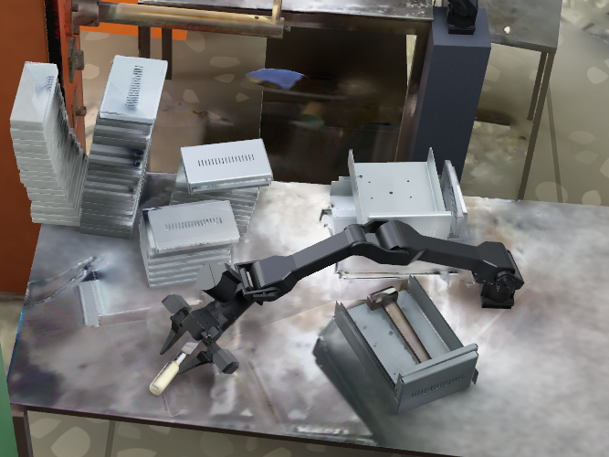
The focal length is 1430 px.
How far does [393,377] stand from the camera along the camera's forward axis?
2802 millimetres

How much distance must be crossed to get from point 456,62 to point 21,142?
1.173m

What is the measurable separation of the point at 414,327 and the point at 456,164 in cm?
96.9

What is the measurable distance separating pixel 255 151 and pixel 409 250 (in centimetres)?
44.4

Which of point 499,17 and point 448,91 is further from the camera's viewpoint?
point 499,17

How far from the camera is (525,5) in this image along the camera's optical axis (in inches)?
153.25

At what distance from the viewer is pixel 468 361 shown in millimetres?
2723

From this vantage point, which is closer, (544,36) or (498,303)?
(498,303)

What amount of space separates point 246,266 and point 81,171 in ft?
1.745

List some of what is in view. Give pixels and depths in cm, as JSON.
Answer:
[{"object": "grey vented panel", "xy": [191, 161], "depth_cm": 291.4}, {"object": "grey metal stand", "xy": [518, 5], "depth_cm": 389.0}]

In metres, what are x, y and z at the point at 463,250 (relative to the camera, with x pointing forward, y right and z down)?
(2.791, 0.311, 0.044)

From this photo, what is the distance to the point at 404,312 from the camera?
9.560 ft

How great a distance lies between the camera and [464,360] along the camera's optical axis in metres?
2.715

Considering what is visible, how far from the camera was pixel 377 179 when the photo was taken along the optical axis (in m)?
3.075

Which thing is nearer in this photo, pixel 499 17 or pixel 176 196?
pixel 176 196

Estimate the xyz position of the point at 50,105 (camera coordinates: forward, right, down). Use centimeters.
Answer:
(284.2, -50.6, -24.5)

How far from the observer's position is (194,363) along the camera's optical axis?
8.879 ft

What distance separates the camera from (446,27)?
11.426 feet
